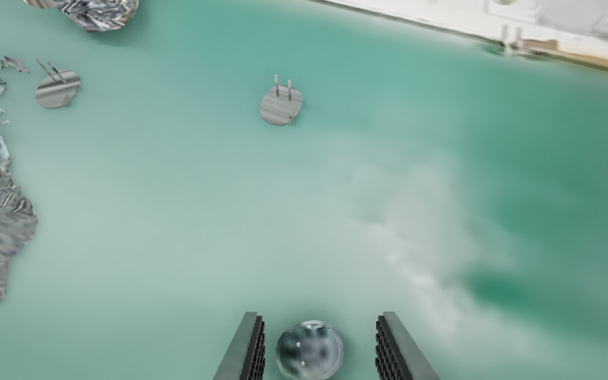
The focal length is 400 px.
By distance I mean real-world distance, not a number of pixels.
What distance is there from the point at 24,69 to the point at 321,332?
0.721 feet

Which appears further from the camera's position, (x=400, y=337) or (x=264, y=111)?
(x=264, y=111)

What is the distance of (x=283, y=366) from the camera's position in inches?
6.24

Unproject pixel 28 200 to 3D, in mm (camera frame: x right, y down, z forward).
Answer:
(-136, 5, 199)

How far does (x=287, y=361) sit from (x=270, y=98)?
0.135 meters

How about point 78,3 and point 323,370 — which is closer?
point 323,370

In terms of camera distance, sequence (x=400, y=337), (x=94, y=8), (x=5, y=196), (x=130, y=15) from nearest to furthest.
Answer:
(x=400, y=337), (x=5, y=196), (x=94, y=8), (x=130, y=15)

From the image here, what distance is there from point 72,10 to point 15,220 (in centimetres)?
11.6

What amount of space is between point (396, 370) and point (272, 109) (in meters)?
0.147

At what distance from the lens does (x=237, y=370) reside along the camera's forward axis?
11.2cm

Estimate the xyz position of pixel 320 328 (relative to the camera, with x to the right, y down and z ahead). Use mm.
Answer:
(7, 56, 164)

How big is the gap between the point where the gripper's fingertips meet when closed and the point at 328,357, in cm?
1.3

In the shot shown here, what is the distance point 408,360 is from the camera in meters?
0.117

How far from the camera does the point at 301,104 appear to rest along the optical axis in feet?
0.723

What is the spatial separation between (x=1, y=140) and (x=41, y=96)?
1.22 inches

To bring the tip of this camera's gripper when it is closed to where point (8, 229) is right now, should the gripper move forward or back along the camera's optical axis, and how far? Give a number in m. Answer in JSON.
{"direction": "forward", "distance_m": 0.035}

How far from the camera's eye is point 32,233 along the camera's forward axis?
0.192m

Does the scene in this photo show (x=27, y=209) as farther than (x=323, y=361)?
Yes

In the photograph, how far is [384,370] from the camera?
0.134 meters

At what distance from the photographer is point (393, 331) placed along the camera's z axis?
0.135 meters

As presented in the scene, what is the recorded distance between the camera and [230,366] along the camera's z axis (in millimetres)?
114

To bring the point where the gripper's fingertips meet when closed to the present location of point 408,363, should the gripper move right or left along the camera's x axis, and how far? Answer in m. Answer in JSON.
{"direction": "right", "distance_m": 0.024}

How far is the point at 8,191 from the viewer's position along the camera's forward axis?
19.5 centimetres

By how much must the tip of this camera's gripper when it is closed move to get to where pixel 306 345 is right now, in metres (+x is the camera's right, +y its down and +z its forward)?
(-0.005, 0.006, 0.010)

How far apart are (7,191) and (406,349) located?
19.5cm

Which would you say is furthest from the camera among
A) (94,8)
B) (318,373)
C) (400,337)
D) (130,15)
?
(130,15)

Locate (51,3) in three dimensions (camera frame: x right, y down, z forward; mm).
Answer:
(-144, -106, 229)
